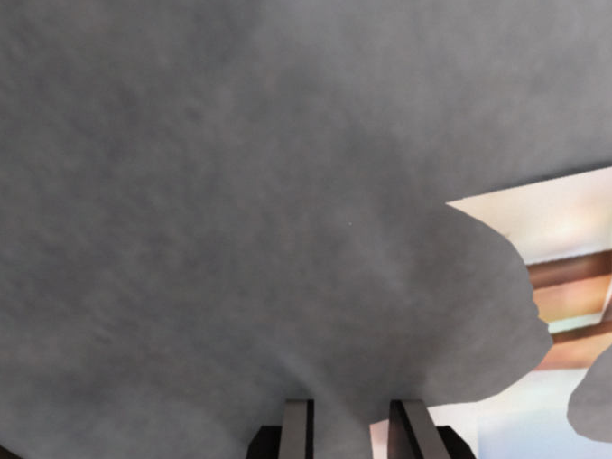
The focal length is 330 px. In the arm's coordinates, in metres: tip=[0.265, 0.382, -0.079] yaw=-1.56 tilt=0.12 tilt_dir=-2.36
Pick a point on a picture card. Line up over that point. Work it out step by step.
Picture card: at (585, 295)
Going straight down, the gripper lands at: (348, 422)
Error right in the image ≈ 0.054 m
Error up in the image ≈ 0.033 m
Image right, in the arm's axes = (cos(yaw), sin(yaw)) = (cos(-1.56), sin(-1.56)) = (0.011, -1.000)
Image up, in the arm's axes = (-sin(yaw), cos(yaw)) = (1.000, 0.011)
Move = error right · image right + error up · image up = 0.054 · (0.011, -1.000) + 0.033 · (1.000, 0.011) = (0.034, -0.054) m
Goal = tip + move = (0.265, 0.382) + (0.034, -0.054) = (0.299, 0.328) m
Distance to move = √(0.034² + (-0.054)²) = 0.064 m
Lined up before moving (within 0.02 m)? 0.064 ≥ 0.02, so no
